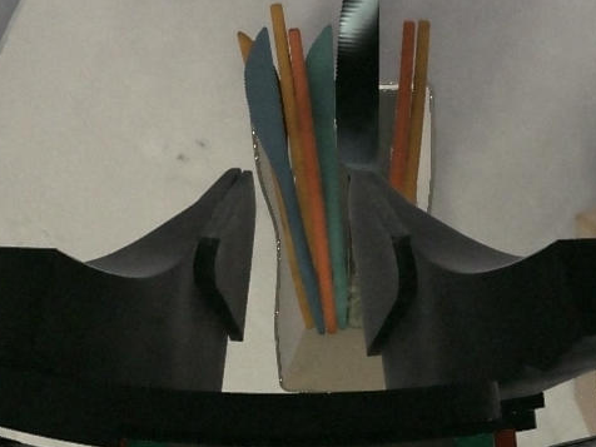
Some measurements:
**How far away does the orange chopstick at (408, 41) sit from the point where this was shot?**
Along the camera's viewing axis, the orange chopstick at (408, 41) is 16.2 cm out.

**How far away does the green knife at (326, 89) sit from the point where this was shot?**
Along the camera's viewing axis, the green knife at (326, 89) is 18.2 cm out.

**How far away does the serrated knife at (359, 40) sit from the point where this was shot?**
Along the camera's viewing axis, the serrated knife at (359, 40) is 16.8 cm out.

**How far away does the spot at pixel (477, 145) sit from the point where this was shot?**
Along the camera's viewing axis, the spot at pixel (477, 145) is 24.5 cm out.

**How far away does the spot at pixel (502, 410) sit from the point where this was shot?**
Along the camera's viewing axis, the spot at pixel (502, 410) is 7.5 cm out.

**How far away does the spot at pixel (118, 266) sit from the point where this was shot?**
Along the camera's viewing axis, the spot at pixel (118, 266) is 7.2 cm out.

